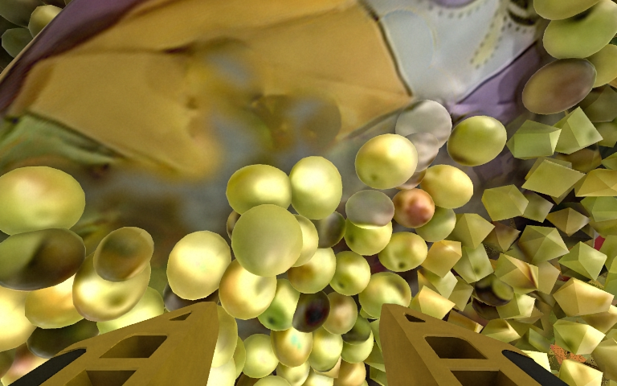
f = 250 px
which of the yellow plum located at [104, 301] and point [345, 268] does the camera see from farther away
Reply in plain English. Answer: It's point [345, 268].
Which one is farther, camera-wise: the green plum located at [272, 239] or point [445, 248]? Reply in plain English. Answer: Point [445, 248] lies farther out.
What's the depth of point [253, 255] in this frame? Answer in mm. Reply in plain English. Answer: 128 mm from the camera.
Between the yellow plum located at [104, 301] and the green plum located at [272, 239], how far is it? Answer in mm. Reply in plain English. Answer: 92 mm or so.
